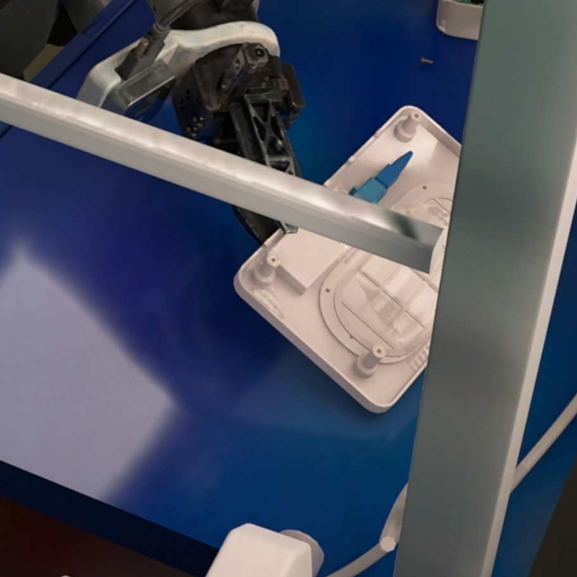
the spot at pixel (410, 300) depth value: 86.2 cm
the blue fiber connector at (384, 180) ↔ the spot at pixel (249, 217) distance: 8.2 cm
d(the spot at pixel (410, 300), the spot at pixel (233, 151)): 12.8 cm
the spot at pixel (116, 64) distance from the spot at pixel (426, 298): 20.6 cm
